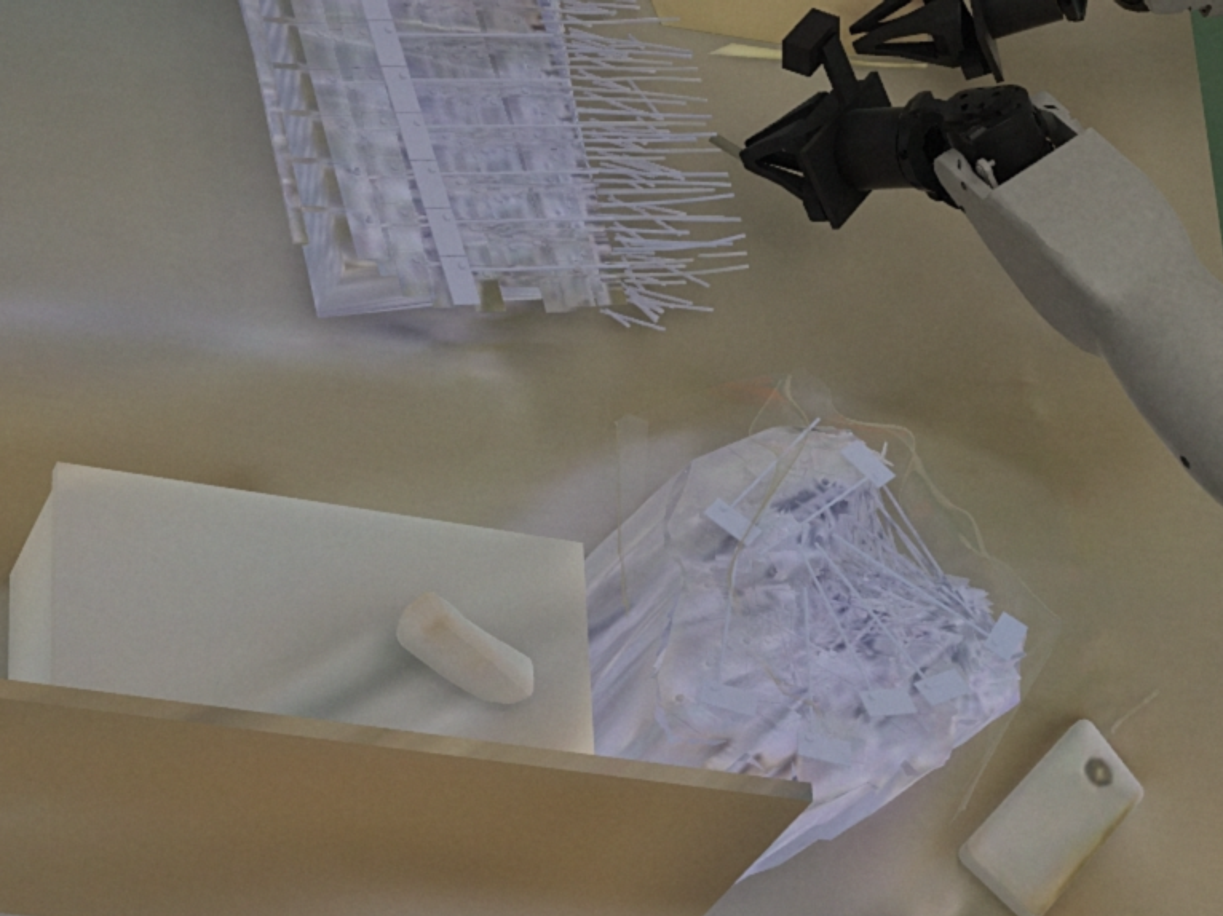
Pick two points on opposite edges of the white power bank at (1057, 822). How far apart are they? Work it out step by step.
Physical span ≈ 7.0 cm
Edge pixels: (1017, 785), (1093, 855)
Apparent span = √((1093 - 1017)² + (855 - 785)²) = 103 px
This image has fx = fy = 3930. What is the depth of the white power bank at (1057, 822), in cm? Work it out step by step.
Distance from the camera = focal length · physical span / apparent span = 3930 · 7.0 / 103 = 267.1 cm
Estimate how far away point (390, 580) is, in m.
2.443
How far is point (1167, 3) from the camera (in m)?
2.879
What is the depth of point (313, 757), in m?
2.237
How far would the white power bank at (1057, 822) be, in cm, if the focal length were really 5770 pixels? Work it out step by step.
Distance from the camera = focal length · physical span / apparent span = 5770 · 7.0 / 103 = 392.1 cm
